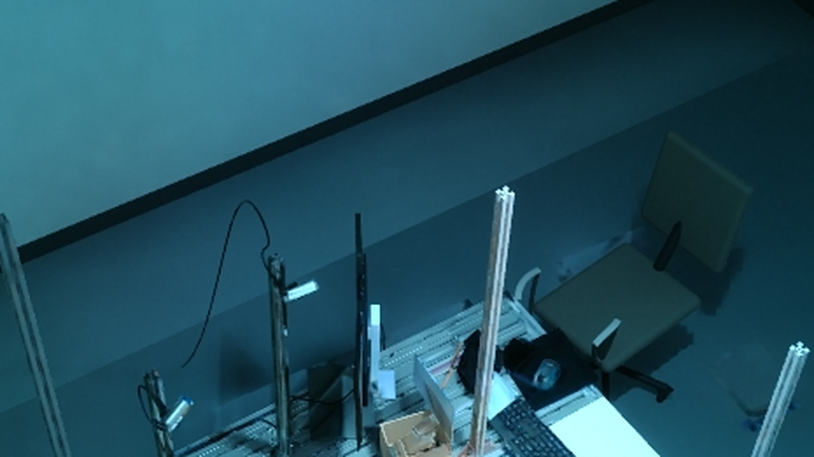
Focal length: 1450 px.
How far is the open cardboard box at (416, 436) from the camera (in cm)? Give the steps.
Physical span: about 13.3 cm
Edges: (392, 445), (439, 429)
Span in pixels = sqrt((439 - 392)^2 + (445 - 429)^2) = 50 px
Distance = focal length * physical span / span in pixels = 1450 * 13.3 / 50 = 385.7 cm
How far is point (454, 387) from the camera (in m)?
4.089
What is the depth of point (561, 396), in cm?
407.5
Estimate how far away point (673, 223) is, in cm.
470.4
